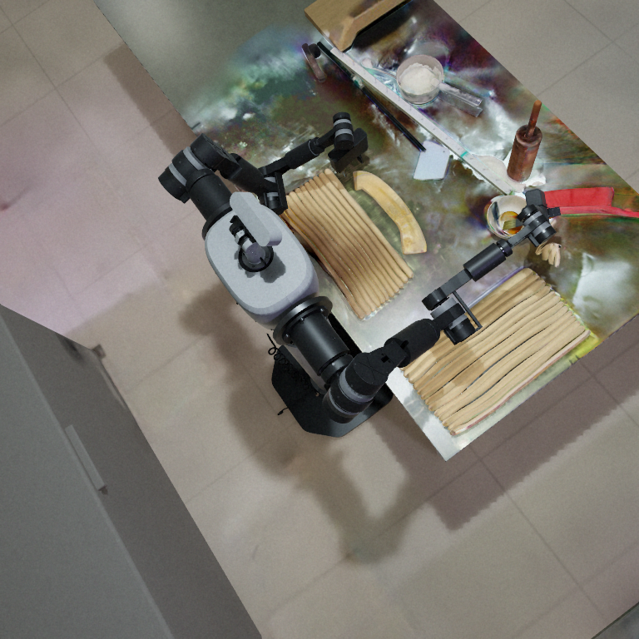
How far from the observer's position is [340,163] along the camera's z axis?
2168mm

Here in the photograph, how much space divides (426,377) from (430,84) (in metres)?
1.06

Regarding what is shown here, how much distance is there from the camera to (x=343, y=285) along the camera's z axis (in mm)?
2193

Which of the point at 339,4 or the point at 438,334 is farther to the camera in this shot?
the point at 339,4

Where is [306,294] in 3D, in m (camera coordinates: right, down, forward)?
(-0.032, -0.061, 1.608)

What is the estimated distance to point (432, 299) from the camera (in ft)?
5.85

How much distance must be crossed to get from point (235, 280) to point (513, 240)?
76.8 cm

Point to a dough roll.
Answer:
(472, 415)

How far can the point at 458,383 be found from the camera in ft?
6.69

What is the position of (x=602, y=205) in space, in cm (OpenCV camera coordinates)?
(92.7, -37.4, 211.7)

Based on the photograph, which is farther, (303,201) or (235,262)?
(303,201)

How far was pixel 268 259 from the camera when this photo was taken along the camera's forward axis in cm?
161.0

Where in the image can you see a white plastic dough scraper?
[425,167]

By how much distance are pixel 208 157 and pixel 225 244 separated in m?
0.31

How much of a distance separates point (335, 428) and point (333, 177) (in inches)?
43.80

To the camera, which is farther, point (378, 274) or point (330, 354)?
point (378, 274)

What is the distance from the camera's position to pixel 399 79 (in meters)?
2.38

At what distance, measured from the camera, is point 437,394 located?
2.03m

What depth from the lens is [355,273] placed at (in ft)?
7.22
